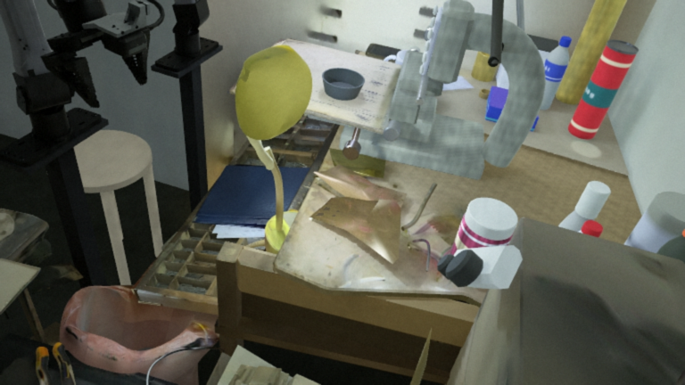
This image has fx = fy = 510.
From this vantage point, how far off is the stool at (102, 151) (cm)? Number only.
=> 155.9
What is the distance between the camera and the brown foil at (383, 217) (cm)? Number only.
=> 90.3
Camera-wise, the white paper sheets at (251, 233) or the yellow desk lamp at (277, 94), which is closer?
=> yellow desk lamp
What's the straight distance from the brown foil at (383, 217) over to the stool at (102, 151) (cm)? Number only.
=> 105.1
